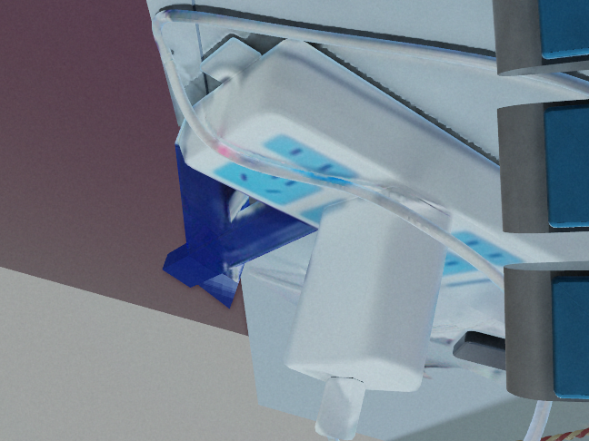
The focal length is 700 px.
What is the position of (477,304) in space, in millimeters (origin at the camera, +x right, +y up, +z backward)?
(90, -41, -346)

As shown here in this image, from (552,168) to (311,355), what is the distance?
0.442 feet

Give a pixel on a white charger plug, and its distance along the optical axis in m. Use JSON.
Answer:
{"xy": [360, 263], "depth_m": 0.241}

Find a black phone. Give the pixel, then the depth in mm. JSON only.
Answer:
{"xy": [472, 343], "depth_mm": 488}

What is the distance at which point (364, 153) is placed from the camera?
236 mm

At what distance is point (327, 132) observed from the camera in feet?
0.751

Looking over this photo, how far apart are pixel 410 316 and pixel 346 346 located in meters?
0.026

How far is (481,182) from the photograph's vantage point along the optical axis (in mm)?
260

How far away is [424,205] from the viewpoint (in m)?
0.250

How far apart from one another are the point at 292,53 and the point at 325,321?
0.300 feet

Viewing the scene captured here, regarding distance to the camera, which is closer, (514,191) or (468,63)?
(514,191)

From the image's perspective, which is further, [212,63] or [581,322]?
[212,63]

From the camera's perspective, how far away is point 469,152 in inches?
10.22

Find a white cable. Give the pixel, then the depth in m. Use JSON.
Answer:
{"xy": [203, 18], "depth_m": 0.226}

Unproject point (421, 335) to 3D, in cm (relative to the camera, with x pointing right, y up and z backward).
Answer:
(4.3, -3.9, -23.9)

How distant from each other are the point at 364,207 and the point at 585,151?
0.131 m

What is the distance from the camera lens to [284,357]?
0.257 meters

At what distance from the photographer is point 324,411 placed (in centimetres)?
24.3

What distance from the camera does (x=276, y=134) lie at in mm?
235

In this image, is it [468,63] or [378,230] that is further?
[378,230]
